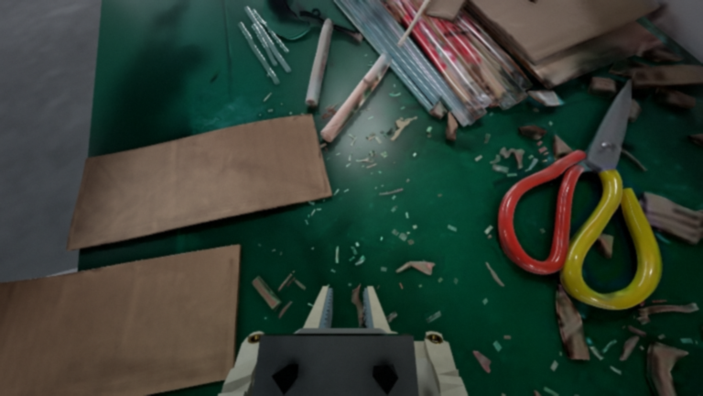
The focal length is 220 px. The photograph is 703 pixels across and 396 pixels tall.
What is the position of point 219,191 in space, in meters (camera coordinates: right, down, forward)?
(-0.119, -0.006, 0.195)

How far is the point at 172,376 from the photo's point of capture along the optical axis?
0.15m

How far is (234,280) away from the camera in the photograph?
174mm

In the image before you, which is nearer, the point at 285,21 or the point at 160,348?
the point at 160,348

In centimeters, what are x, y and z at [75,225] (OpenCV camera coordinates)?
(-24.0, 2.4, 18.9)

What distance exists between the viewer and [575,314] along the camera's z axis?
6.35 inches

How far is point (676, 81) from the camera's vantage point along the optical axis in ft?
0.75

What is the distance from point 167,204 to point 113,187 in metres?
0.06

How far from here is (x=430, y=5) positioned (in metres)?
0.27

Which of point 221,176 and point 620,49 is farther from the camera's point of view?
point 620,49

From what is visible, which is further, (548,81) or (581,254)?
(548,81)

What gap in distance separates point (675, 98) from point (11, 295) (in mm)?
639

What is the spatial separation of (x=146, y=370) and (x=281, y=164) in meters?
0.18

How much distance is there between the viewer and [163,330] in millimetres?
162

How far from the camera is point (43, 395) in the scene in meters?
0.15

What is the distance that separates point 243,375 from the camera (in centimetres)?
7.4

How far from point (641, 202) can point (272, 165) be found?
334mm
